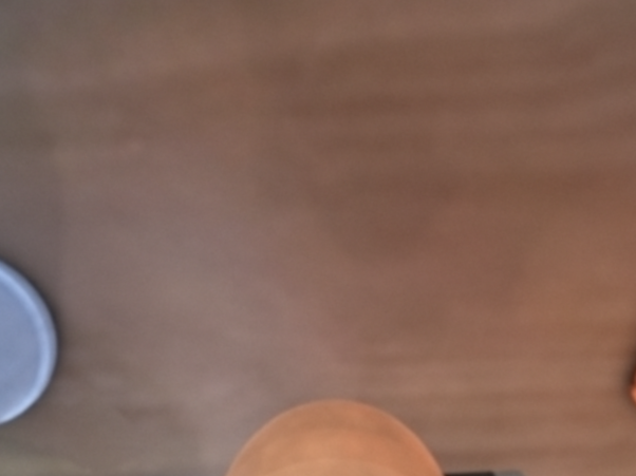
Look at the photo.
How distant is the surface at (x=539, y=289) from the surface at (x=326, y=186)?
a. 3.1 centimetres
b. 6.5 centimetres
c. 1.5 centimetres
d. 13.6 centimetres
b
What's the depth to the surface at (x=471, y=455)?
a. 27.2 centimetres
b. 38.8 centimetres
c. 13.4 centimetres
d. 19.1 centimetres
c
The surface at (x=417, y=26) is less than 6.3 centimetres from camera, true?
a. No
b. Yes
a
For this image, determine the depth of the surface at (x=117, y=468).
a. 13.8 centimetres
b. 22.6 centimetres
a
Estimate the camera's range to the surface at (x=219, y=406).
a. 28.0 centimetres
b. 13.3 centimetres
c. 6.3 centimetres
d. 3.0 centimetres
b
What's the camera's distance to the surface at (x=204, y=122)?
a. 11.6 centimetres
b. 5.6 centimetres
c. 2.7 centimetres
a
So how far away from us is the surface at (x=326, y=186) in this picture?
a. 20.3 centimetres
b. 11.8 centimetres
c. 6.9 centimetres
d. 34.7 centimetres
b
